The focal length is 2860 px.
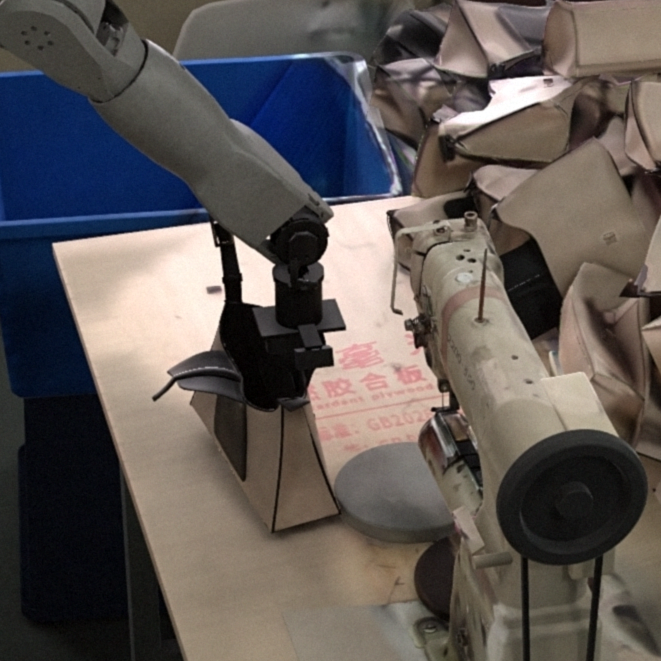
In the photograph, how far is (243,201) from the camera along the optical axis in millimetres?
3273

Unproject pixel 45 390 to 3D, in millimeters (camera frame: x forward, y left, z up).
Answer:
(4293, 427, -90)

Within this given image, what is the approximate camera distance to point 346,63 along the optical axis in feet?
14.977

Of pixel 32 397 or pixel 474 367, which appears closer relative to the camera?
pixel 474 367

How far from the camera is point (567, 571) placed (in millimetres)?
2984

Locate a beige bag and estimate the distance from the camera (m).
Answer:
(538,129), 3.943 m

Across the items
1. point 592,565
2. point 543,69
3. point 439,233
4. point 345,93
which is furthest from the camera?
point 345,93

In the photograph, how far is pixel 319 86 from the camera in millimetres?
4584

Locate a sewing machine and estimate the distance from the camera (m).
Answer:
(508,450), 2.930 m

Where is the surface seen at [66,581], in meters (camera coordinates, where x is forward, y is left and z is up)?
(4.475, 0.412, -0.392)

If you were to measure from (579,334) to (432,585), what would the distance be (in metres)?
0.440

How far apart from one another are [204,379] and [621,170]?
720 mm

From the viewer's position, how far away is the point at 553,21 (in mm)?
4092

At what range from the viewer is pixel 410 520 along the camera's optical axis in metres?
3.385

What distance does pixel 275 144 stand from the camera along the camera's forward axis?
4628mm

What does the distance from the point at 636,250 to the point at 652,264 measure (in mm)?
192

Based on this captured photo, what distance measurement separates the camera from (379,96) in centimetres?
439.4

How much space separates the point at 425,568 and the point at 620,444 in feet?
1.773

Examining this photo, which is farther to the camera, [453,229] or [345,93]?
[345,93]
